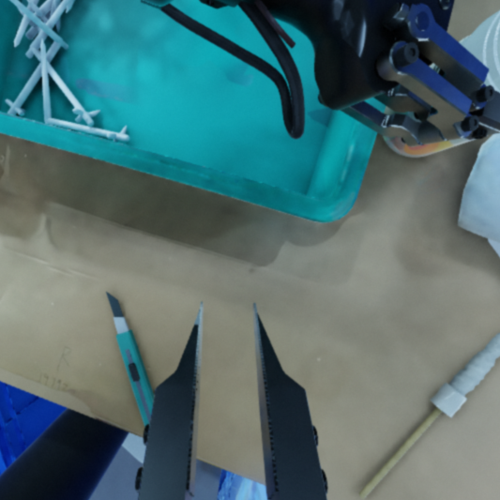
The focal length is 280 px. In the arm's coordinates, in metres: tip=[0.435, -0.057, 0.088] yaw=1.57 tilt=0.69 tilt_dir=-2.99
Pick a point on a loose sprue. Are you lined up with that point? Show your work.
Loose sprue: pixel (50, 32)
Spot straight below the gripper: (244, 255)
Gap right in the image ~ -0.166 m
Gap up in the image ~ 0.193 m
Image right, in the arm's axes = (cos(yaw), sin(yaw)) = (cos(1.57), sin(1.57)) = (0.001, 1.000)
Image up, in the arm's axes = (-sin(yaw), cos(yaw)) = (-1.000, 0.001)
Move = gap right * image right + gap up * image up = -0.166 * (0.001, 1.000) + 0.193 * (-1.000, 0.001) = (-0.193, -0.166) m
Target = tip + move = (0.435, -0.057) + (-0.193, -0.166) = (0.242, -0.223) m
Distance to move = sqrt((-0.193)**2 + (-0.166)**2) = 0.255 m
Lined up (within 0.02 m)? 0.255 >= 0.02, so no
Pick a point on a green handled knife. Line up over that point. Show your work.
Green handled knife: pixel (134, 371)
Spot straight below the gripper: (244, 255)
Gap right in the image ~ -0.104 m
Gap up in the image ~ -0.112 m
Image right, in the arm's axes = (cos(yaw), sin(yaw)) = (cos(1.57), sin(1.57)) = (0.001, 1.000)
Image up, in the arm's axes = (-sin(yaw), cos(yaw)) = (-1.000, 0.001)
Move = gap right * image right + gap up * image up = -0.104 * (0.001, 1.000) + (-0.112) * (-1.000, 0.001) = (0.112, -0.104) m
Target = tip + move = (0.435, -0.057) + (0.112, -0.104) = (0.547, -0.161) m
Distance to move = sqrt(0.112**2 + (-0.104)**2) = 0.153 m
Lined up already (within 0.02 m)? 0.153 >= 0.02, so no
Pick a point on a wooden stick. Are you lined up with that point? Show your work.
Wooden stick: pixel (470, 378)
Spot straight below the gripper: (244, 255)
Gap right in the image ~ 0.184 m
Gap up in the image ~ -0.096 m
Image right, in the arm's axes = (cos(yaw), sin(yaw)) = (cos(1.57), sin(1.57)) = (0.001, 1.000)
Image up, in the arm's axes = (-sin(yaw), cos(yaw)) = (-1.000, 0.001)
Move = gap right * image right + gap up * image up = 0.184 * (0.001, 1.000) + (-0.096) * (-1.000, 0.001) = (0.096, 0.184) m
Target = tip + move = (0.435, -0.057) + (0.096, 0.184) = (0.531, 0.127) m
Distance to move = sqrt(0.096**2 + 0.184**2) = 0.208 m
Lined up (within 0.02 m)? 0.208 >= 0.02, so no
